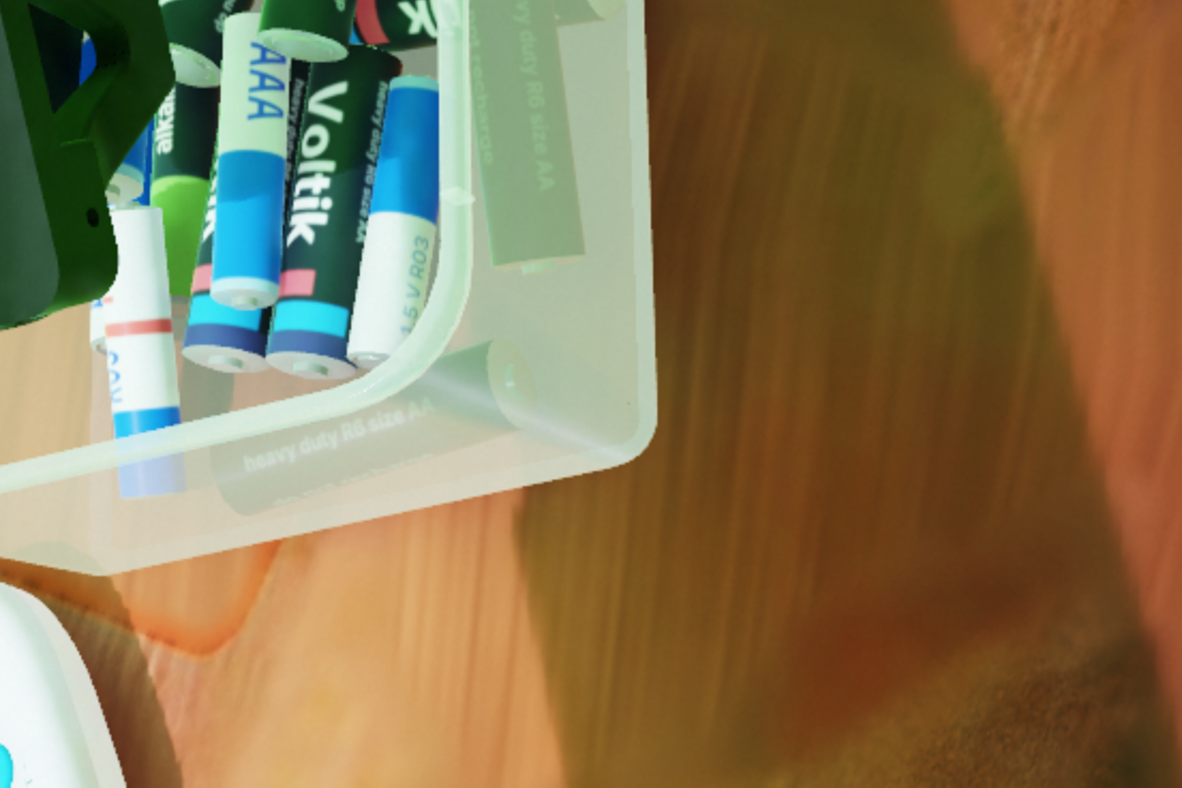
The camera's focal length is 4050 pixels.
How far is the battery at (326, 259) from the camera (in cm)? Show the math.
Actual span ~ 5.2 cm
Edges: (309, 378), (359, 42)
Span in the image = sqrt((359 - 309)**2 + (378 - 42)**2) = 340 px
Distance from the camera = focal length * actual span / span in the image = 4050 * 5.2 / 340 = 61.9 cm
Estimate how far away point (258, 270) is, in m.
0.60
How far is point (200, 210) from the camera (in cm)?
62.8
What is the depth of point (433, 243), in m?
0.61
